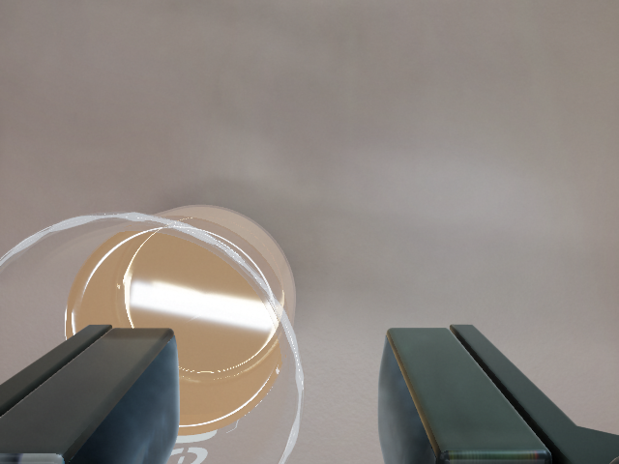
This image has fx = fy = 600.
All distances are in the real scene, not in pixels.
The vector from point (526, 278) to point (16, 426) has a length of 20.0 centimeters.
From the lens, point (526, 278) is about 22.7 centimeters away.
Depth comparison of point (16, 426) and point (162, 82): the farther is point (162, 82).
